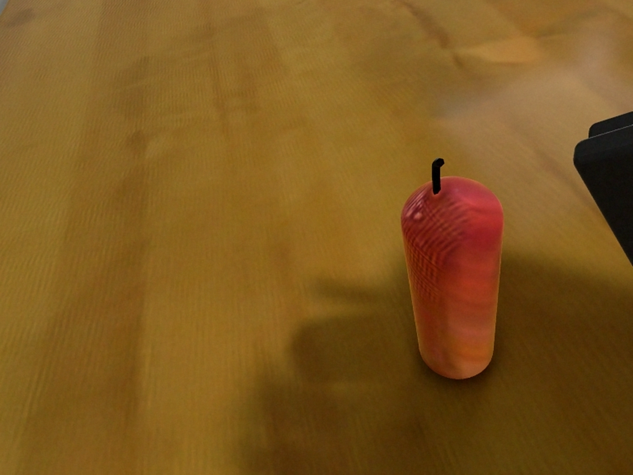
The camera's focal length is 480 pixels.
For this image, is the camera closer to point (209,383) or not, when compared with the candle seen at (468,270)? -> No
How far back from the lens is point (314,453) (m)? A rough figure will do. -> 0.16 m
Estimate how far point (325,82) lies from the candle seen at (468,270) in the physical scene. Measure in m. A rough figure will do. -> 0.22 m
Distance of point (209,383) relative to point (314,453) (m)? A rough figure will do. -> 0.05 m
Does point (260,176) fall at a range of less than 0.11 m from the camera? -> No
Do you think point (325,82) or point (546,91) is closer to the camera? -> Point (546,91)
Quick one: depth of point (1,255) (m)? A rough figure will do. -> 0.27 m
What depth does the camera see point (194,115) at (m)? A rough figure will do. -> 0.32 m
